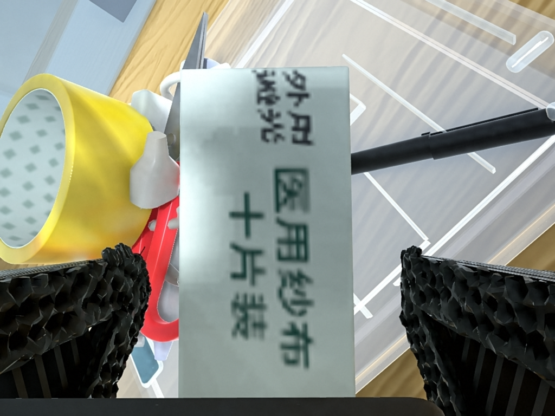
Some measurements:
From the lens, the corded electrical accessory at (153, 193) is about 0.16 m away.
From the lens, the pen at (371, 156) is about 0.16 m away.
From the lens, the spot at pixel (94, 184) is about 0.15 m away.
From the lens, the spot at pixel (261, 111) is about 0.11 m away.
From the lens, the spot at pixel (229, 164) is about 0.11 m away.
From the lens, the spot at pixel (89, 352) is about 0.08 m away.
